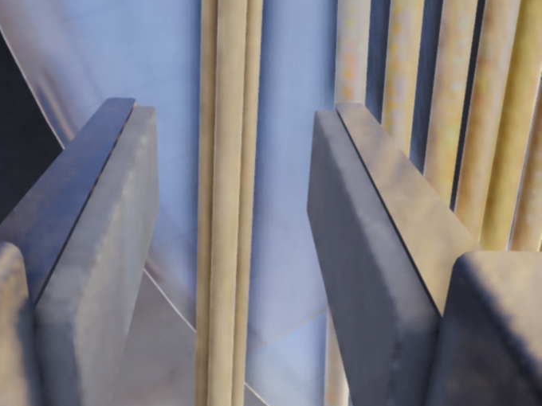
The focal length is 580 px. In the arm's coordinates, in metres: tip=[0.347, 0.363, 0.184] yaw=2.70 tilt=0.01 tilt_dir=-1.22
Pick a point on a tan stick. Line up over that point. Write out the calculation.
Tan stick: pixel (483, 103)
Spot straight below the gripper: (236, 43)
Error right in the picture ~ 0.077 m
Error up in the picture ~ -0.018 m
Picture right, in the arm's axes = (cos(yaw), sin(yaw)) = (cos(2.70), sin(2.70)) = (-0.904, 0.427)
Picture up, in the arm's axes = (-sin(yaw), cos(yaw)) = (-0.427, -0.904)
Move = error right * picture right + error up * picture up = 0.077 * (-0.904, 0.427) + (-0.018) * (-0.427, -0.904) = (-0.062, 0.049) m
New position = tip + move = (0.347, 0.363) + (-0.062, 0.049) = (0.285, 0.412) m
Distance to move = sqrt((-0.062)**2 + 0.049**2) = 0.079 m
Lined up already (within 0.02 m)? 0.079 >= 0.02, so no
